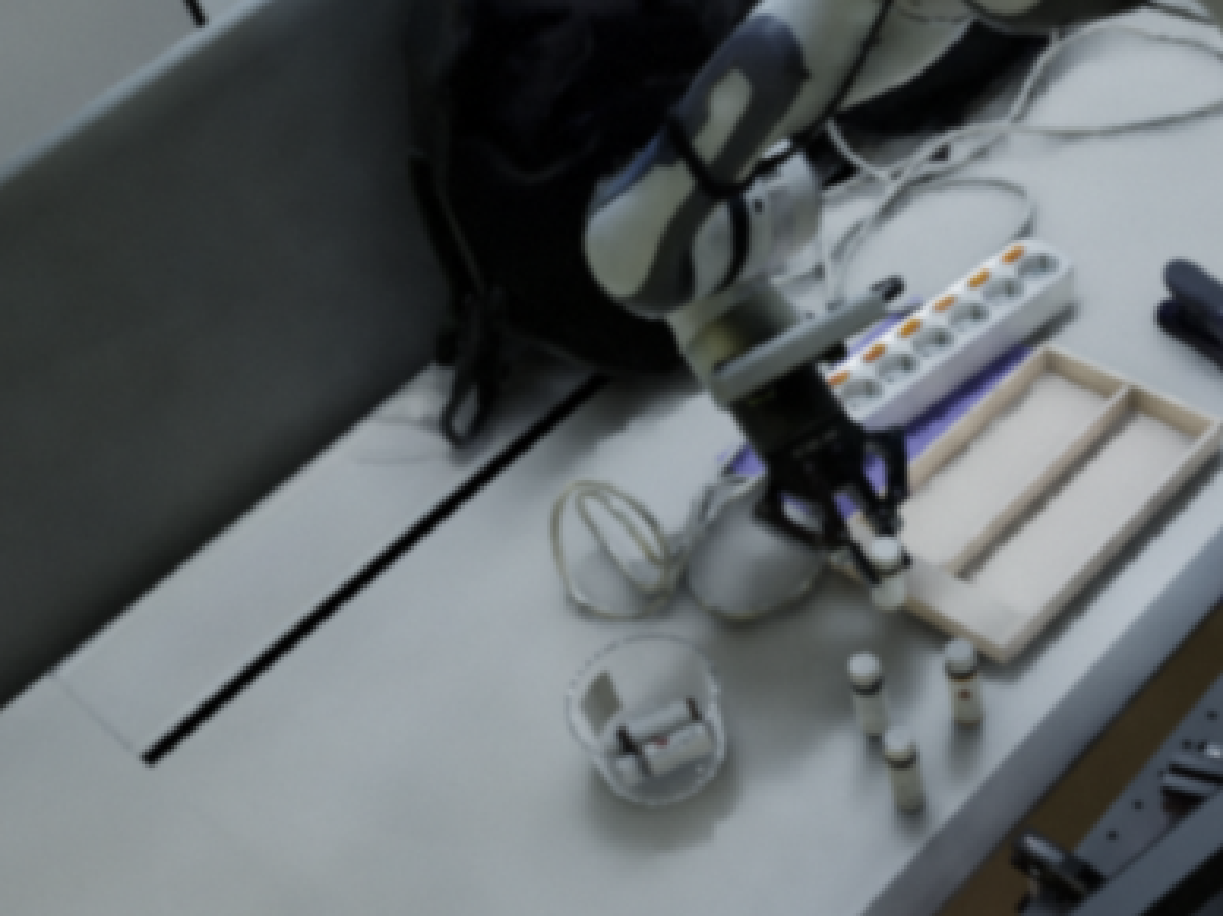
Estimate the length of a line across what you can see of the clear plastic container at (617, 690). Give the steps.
Actual size ≈ 12.8 cm
Opposite edges: (644, 634), (644, 802)
Apparent size = 802 - 634 = 168 px
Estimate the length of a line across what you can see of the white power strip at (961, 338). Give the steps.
Actual size ≈ 8.1 cm
Opposite edges: (932, 297), (982, 368)
Apparent size = √((982 - 932)² + (368 - 297)²) = 87 px
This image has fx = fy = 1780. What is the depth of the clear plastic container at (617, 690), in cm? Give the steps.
Distance = focal length · actual size / apparent size = 1780 · 12.8 / 168 = 135.6 cm
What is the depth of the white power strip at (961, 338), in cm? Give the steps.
Distance = focal length · actual size / apparent size = 1780 · 8.1 / 87 = 165.7 cm
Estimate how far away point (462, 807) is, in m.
1.38
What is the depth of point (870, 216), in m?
1.74
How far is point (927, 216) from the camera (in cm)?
173.7
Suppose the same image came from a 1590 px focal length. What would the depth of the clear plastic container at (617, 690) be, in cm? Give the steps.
Distance = focal length · actual size / apparent size = 1590 · 12.8 / 168 = 121.1 cm
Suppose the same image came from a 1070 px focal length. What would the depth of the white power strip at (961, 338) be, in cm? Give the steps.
Distance = focal length · actual size / apparent size = 1070 · 8.1 / 87 = 99.6 cm
